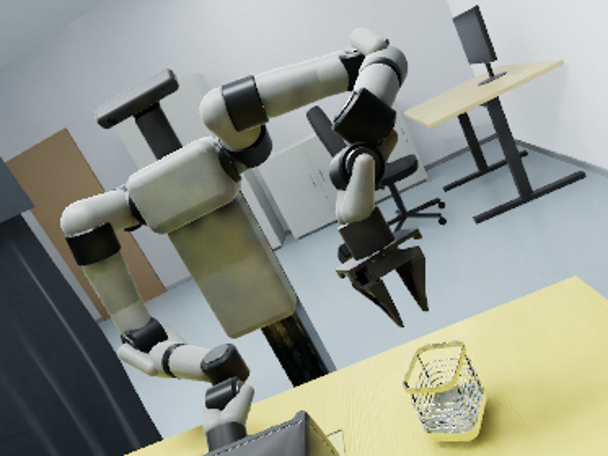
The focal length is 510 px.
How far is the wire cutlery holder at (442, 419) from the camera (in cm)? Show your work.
Physical size ≈ 14.5 cm
Edges: (424, 345), (467, 441)
Size in the image = √((467 - 424)² + (441 - 345)²) = 105 px
Depth = focal length · physical size / size in the image = 510 · 14.5 / 105 = 70.4 cm
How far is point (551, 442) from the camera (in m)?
0.627
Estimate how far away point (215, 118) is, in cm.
87.5
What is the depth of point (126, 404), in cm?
228.1
